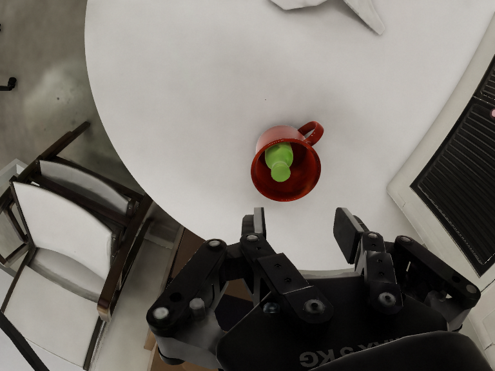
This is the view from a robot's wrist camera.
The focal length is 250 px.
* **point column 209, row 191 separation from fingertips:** 28.1 cm
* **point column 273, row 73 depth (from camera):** 33.0 cm
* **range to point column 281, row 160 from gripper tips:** 12.4 cm
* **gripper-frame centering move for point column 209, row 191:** left by 10.1 cm / down by 7.3 cm
